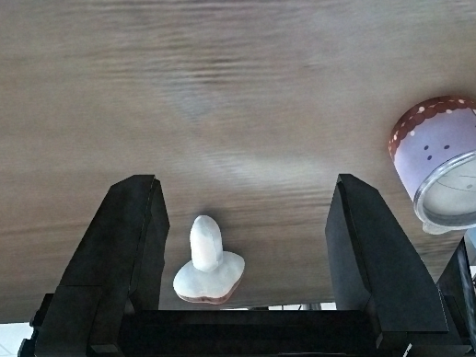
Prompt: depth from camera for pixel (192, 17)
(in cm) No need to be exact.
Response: 20 centimetres.

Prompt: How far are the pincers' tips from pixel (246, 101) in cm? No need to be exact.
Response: 12 centimetres.

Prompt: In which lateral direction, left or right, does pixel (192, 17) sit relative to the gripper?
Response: Left.

